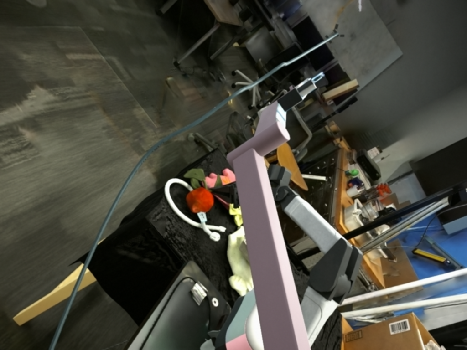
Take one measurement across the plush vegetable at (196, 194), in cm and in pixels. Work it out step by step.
Physical span ≈ 7.8 cm
Edge pixels: (186, 196), (211, 193)
Span in pixels = √((211 - 186)² + (196 - 193)²) = 25 px
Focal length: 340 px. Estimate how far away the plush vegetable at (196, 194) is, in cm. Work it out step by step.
Distance = focal length × physical span / span in pixels = 340 × 7.8 / 25 = 106.1 cm
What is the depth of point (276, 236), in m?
0.301
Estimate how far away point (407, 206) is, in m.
1.268
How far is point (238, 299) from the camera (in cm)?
71.7
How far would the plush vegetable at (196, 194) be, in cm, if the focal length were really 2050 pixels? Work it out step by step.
Distance = focal length × physical span / span in pixels = 2050 × 7.8 / 25 = 639.6 cm
